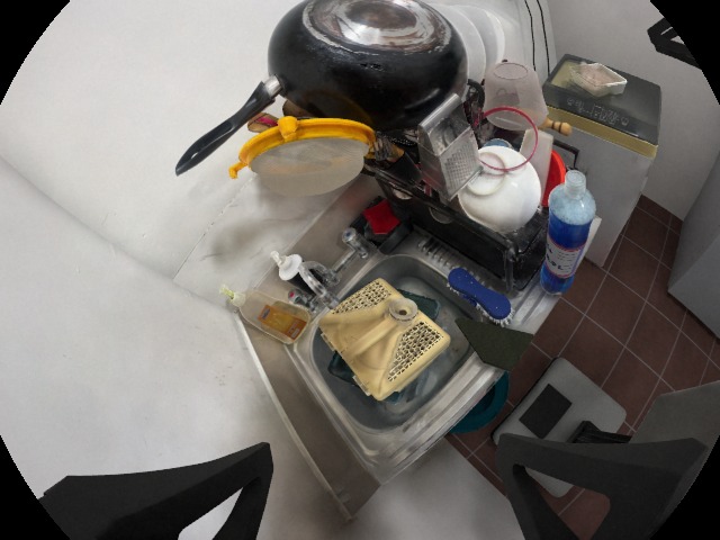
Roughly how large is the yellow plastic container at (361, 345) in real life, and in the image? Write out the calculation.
Real span: about 19.0 cm
Opposite edges: (347, 365), (417, 309)
Apparent span = sqrt((417 - 347)^2 + (365 - 309)^2) = 90 px
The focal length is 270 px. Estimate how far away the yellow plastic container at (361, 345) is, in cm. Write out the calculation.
Depth = focal length * real span / apparent span = 270 * 19.0 / 90 = 57.0 cm
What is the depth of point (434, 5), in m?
0.304
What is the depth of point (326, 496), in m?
0.329
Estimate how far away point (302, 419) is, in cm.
48.8
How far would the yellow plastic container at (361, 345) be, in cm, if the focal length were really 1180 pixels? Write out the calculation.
Depth = focal length * real span / apparent span = 1180 * 19.0 / 90 = 249.1 cm
